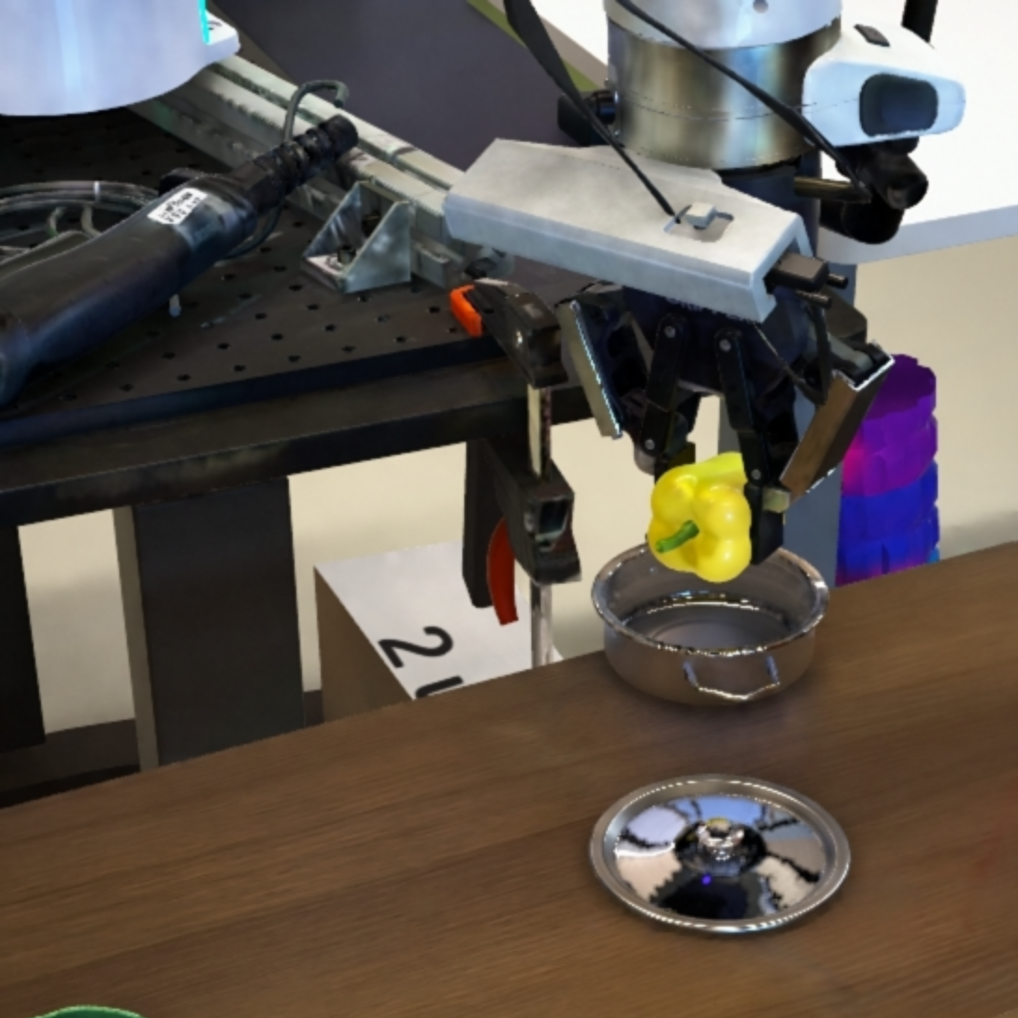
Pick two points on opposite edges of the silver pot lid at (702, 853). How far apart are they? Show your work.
Actual span ≈ 9.8 cm
Endpoints: (589, 853), (849, 853)
Apparent span = 849 - 589 = 260 px
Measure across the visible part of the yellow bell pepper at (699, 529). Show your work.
Actual span ≈ 4.7 cm
Endpoints: (699, 462), (699, 576)
Apparent span = 576 - 462 = 114 px
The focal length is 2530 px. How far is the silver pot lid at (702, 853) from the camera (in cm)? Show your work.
Distance from the camera = focal length · actual span / apparent span = 2530 · 9.8 / 260 = 95.4 cm
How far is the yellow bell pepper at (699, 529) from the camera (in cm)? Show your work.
Distance from the camera = focal length · actual span / apparent span = 2530 · 4.7 / 114 = 104.3 cm
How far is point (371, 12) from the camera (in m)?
1.604
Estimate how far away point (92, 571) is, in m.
2.515
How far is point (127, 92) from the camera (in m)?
1.266
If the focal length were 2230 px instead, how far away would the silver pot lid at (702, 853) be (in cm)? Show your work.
Distance from the camera = focal length · actual span / apparent span = 2230 · 9.8 / 260 = 84.1 cm
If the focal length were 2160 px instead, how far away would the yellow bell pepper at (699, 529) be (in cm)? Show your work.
Distance from the camera = focal length · actual span / apparent span = 2160 · 4.7 / 114 = 89.1 cm
